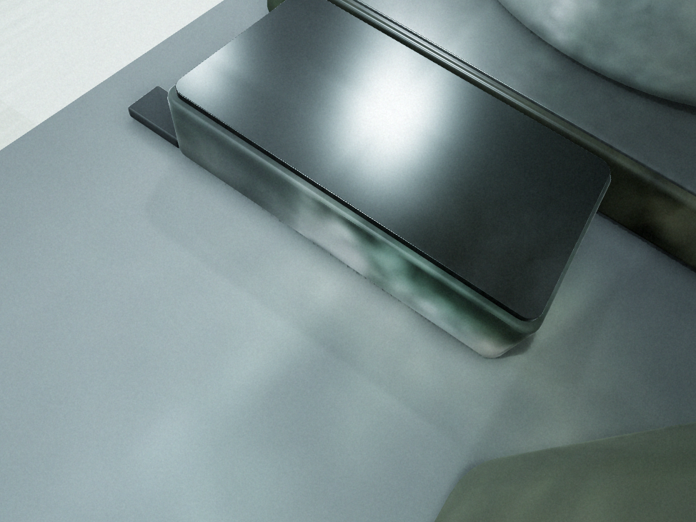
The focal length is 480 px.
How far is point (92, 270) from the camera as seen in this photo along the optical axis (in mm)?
121

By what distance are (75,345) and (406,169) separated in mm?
90

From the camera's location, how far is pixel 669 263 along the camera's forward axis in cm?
15.1

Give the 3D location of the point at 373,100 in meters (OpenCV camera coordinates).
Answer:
(0.007, -0.043, 0.130)

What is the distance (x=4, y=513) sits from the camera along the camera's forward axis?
96mm

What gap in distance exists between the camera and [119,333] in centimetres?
11.5

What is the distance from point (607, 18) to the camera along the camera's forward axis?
0.133 metres

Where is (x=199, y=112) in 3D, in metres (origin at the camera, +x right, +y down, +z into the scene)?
(-0.038, -0.038, 0.122)

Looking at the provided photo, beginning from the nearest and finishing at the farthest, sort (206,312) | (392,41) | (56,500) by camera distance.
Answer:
(56,500)
(206,312)
(392,41)

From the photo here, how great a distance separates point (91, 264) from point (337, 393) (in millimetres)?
70

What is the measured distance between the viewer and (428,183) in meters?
0.119

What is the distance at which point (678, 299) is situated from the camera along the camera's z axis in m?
0.145

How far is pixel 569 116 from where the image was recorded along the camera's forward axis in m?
0.141

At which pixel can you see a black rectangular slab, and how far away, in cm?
(322, 106), 12.6 cm

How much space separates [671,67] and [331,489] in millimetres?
146

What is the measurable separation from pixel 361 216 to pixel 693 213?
3.84 inches

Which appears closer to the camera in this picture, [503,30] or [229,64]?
[229,64]

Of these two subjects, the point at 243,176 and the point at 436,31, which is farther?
the point at 436,31
